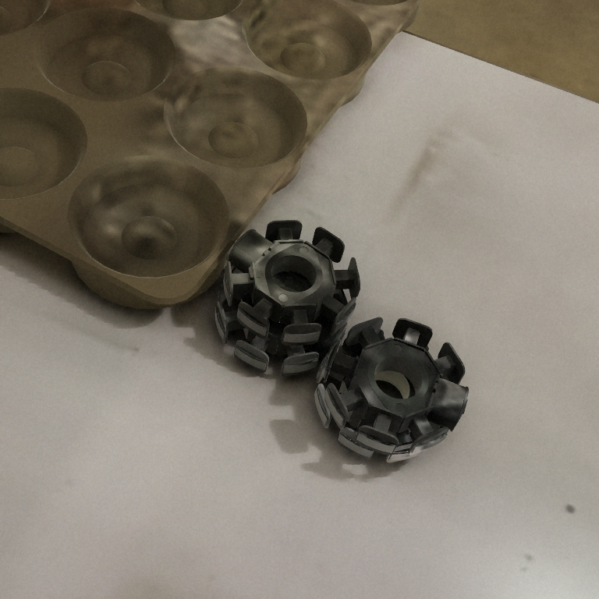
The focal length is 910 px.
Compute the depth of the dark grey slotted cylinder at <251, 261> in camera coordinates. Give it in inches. 22.7 inches
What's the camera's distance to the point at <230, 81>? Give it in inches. 27.5 inches
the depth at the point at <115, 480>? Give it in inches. 20.7 inches
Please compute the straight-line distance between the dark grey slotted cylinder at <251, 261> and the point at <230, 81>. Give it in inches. 7.5 inches
